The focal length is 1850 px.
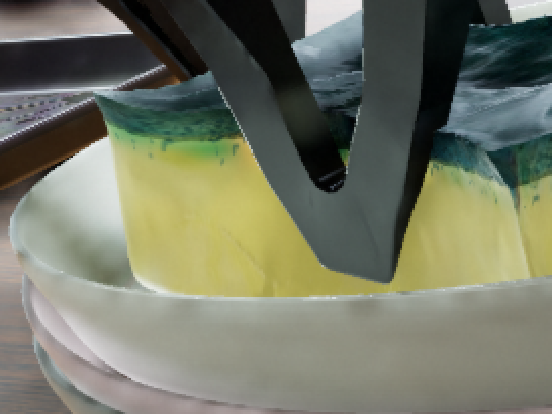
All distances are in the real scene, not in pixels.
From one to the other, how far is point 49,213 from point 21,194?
0.18 m

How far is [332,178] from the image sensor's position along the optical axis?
0.27 metres

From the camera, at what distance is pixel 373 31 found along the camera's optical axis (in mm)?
245

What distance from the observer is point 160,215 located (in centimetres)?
29.6

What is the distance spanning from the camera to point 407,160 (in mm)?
255

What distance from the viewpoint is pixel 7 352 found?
1.216 ft

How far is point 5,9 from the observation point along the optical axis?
0.83 m

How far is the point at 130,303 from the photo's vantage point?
244 millimetres

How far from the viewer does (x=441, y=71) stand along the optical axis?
24.9 cm

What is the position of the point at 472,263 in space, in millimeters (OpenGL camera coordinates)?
(27, -8, -252)

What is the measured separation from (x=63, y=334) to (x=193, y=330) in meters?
0.07

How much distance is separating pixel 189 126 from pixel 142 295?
52mm

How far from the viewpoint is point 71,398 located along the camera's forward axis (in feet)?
0.89

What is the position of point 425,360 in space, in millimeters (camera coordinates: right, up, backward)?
(18, -18, -223)

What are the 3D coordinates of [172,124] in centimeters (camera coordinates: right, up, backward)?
(-1.6, 1.3, -28.9)
